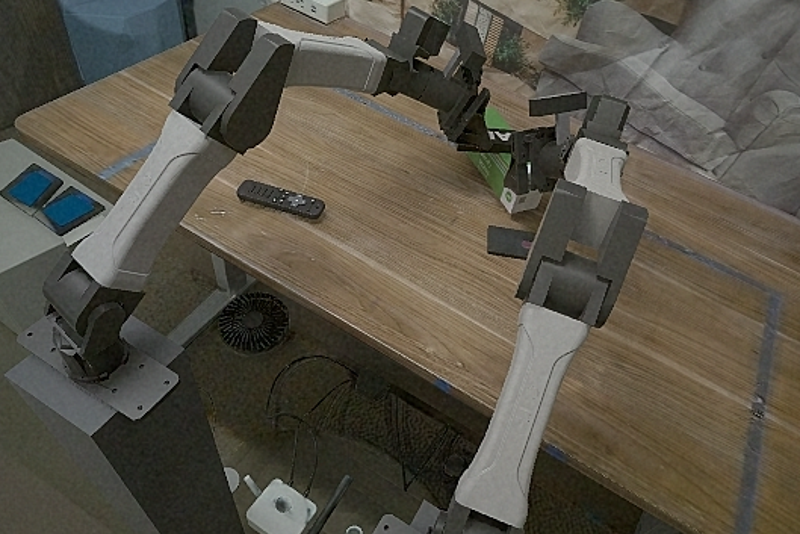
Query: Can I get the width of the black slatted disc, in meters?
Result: 0.22 m
